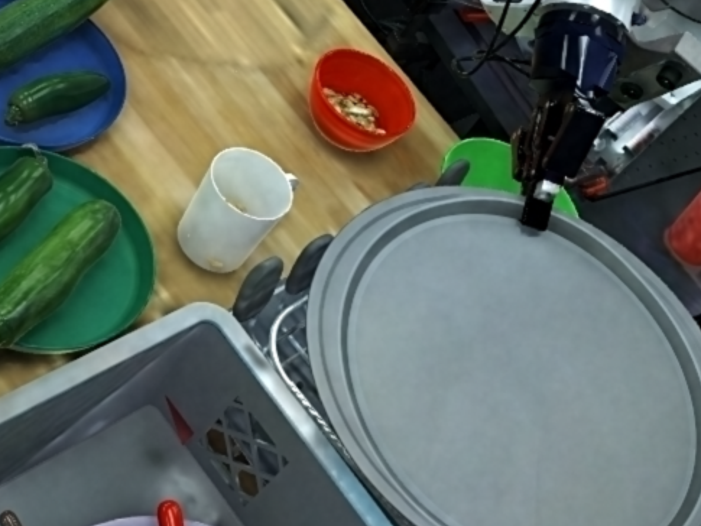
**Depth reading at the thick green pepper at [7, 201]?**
approximately 906 millimetres

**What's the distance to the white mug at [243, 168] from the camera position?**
approximately 1011 millimetres

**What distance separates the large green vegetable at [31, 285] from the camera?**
approximately 859 millimetres

